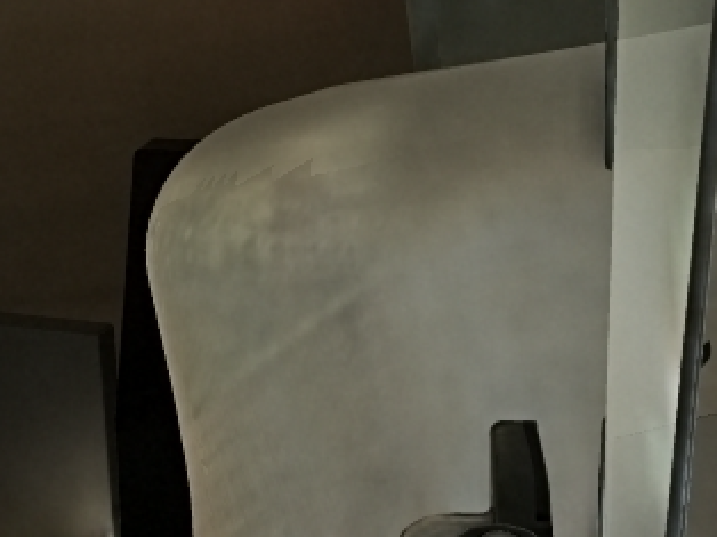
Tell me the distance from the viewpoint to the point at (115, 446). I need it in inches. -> 27
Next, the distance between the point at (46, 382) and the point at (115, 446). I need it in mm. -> 57
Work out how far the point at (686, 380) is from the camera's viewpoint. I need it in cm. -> 18
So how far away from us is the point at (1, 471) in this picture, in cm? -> 71
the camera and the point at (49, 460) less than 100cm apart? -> Yes.
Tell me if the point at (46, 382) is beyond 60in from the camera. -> No.
